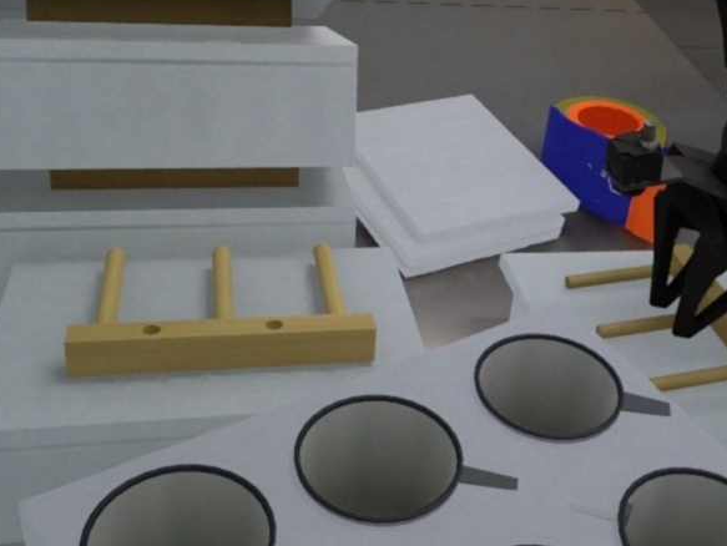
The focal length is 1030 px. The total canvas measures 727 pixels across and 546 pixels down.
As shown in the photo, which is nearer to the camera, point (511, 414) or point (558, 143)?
point (511, 414)

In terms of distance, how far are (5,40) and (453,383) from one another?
0.302m

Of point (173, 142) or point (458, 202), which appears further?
point (458, 202)

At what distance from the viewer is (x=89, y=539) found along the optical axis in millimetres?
295

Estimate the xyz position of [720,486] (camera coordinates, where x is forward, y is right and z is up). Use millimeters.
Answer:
(321, 113, -68)

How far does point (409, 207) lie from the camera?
830mm

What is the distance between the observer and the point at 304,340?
1.563 ft

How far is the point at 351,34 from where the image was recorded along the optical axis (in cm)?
117.7

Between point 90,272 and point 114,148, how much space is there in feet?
0.216

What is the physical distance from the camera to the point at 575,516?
0.309m

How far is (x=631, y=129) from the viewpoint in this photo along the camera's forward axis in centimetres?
93.1

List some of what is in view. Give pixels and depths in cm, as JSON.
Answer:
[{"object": "white rectangular block", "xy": [283, 81], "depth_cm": 54.0}]

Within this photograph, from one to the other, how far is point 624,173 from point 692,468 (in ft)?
0.880

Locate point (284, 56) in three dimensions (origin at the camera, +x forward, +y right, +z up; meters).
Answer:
(0.536, -0.041, 0.113)

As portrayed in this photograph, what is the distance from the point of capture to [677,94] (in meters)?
1.112

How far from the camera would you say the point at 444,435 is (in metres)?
0.333

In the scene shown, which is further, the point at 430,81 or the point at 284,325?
the point at 430,81

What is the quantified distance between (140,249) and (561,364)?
284 millimetres
